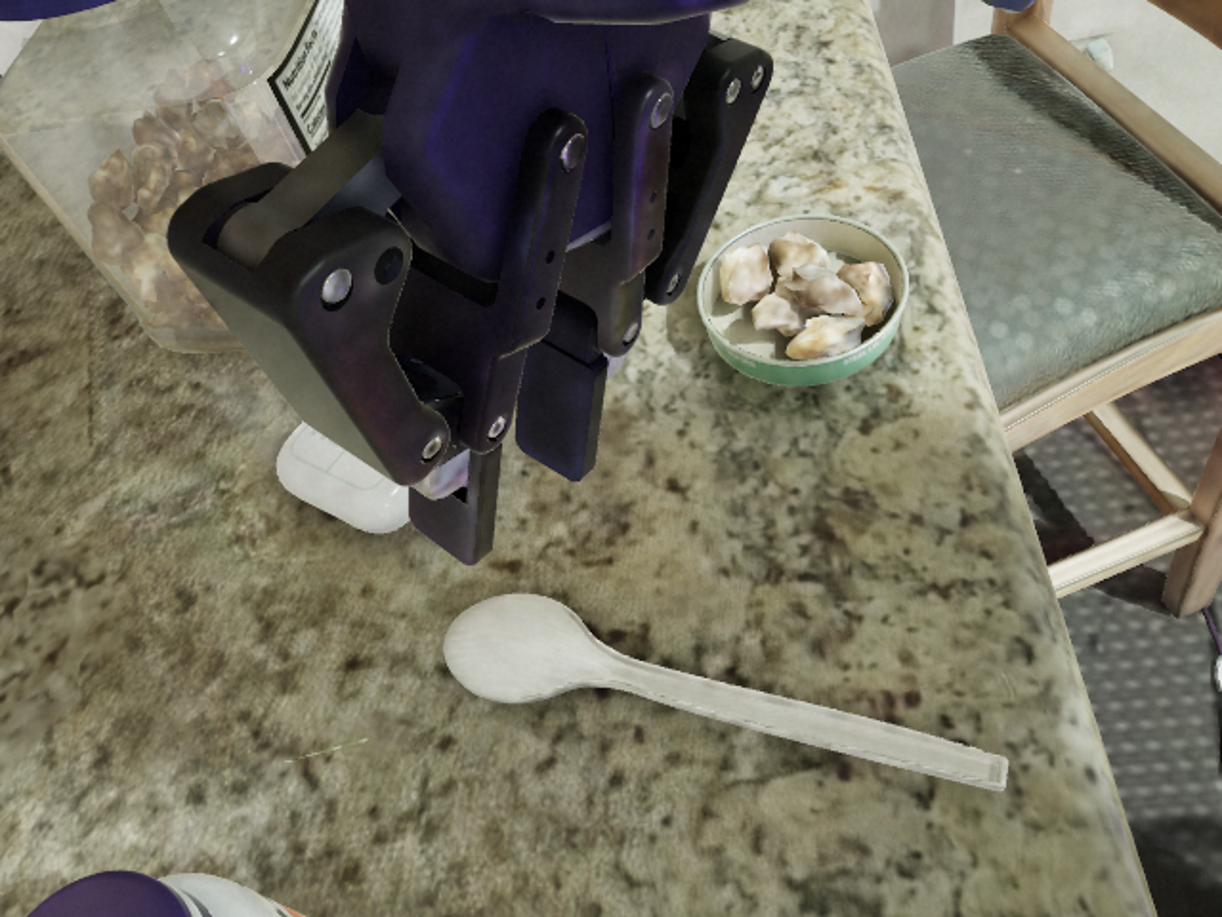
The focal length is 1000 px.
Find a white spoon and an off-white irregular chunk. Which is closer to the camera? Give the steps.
White spoon: pixel (535, 648), depth ≈ 29.8 cm
Off-white irregular chunk: pixel (747, 264), depth ≈ 36.3 cm
Comparison: 29.8 < 36.3
Answer: white spoon
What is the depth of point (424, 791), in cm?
29.3
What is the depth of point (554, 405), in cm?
24.1
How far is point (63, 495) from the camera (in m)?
0.390
